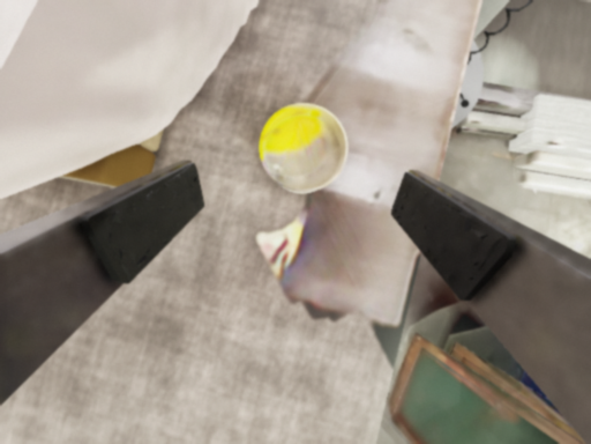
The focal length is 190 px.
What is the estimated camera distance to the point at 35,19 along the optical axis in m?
0.06

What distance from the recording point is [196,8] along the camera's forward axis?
0.11 metres

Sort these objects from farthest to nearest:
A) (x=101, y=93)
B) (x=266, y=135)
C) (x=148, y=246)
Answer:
(x=266, y=135), (x=101, y=93), (x=148, y=246)

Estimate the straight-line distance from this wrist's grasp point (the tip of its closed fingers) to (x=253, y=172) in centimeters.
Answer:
10.6

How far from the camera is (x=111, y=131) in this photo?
0.379 ft

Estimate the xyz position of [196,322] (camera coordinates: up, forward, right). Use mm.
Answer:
(-95, 181, -94)

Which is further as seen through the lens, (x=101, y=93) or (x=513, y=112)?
(x=513, y=112)

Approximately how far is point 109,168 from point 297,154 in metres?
0.14

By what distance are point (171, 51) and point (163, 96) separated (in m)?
0.03

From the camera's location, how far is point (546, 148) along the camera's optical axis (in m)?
0.90

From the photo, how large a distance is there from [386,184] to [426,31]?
0.16 meters

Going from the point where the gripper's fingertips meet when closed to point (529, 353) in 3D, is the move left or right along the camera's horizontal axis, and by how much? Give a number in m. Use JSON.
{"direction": "right", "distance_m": 0.047}

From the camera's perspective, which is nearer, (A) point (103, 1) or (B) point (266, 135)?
(A) point (103, 1)

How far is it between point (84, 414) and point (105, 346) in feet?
0.21

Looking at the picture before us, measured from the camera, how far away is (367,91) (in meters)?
0.19

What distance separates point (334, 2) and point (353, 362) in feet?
1.14

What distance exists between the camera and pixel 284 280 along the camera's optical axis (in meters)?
0.18

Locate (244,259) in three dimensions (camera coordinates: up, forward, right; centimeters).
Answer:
(-3.6, 18.2, -4.9)

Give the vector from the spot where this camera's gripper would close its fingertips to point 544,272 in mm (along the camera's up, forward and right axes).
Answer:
(-26, -55, 48)

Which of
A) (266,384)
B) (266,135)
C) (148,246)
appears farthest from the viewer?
(266,384)

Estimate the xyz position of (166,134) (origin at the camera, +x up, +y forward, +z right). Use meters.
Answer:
(0.085, 0.186, -0.125)

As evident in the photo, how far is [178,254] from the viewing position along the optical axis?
7.19 inches

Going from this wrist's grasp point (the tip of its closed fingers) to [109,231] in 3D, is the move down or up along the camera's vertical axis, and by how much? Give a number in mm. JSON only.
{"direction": "down", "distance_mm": 18}

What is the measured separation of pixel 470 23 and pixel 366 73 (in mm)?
114

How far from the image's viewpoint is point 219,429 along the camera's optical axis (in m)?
0.18

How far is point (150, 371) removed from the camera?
0.591 ft
